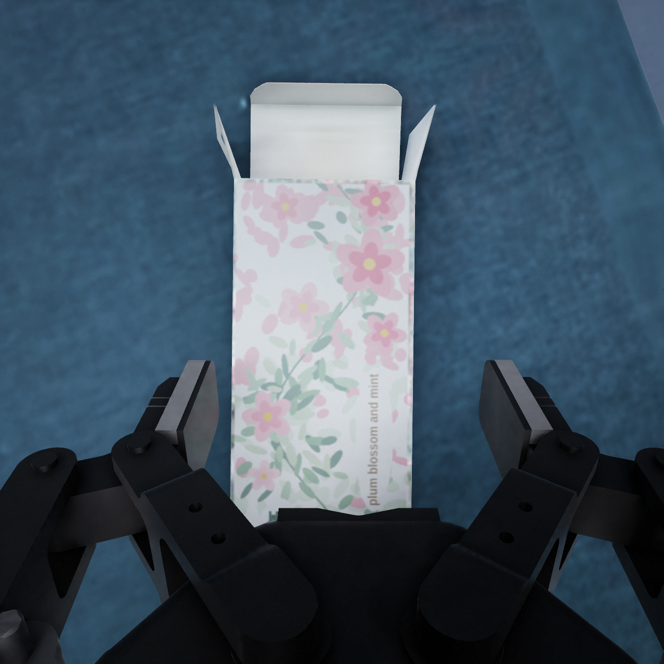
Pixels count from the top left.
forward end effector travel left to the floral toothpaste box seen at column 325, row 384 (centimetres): 0.7
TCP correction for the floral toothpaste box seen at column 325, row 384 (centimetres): 0.7 left; 0.5 down
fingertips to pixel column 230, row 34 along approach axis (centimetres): 10.5
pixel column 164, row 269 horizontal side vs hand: left
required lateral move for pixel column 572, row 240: right
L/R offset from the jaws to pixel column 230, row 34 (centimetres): 4.5 left
